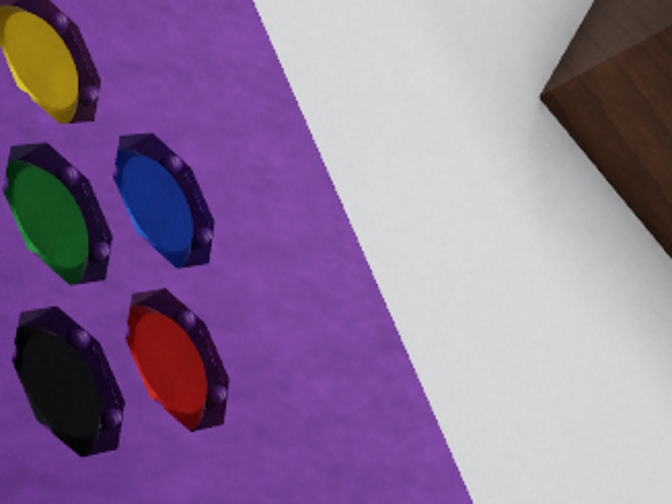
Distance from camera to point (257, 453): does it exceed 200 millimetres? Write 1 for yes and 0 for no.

1

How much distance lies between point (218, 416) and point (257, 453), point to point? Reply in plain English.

The distance is about 6 millimetres.

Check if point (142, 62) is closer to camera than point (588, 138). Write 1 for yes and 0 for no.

1

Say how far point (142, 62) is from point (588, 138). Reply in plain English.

roughly 179 millimetres

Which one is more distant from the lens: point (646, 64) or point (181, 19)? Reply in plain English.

Farther: point (646, 64)

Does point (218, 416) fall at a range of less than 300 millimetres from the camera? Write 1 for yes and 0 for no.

0

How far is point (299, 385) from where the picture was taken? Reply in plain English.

Depth: 426 millimetres.

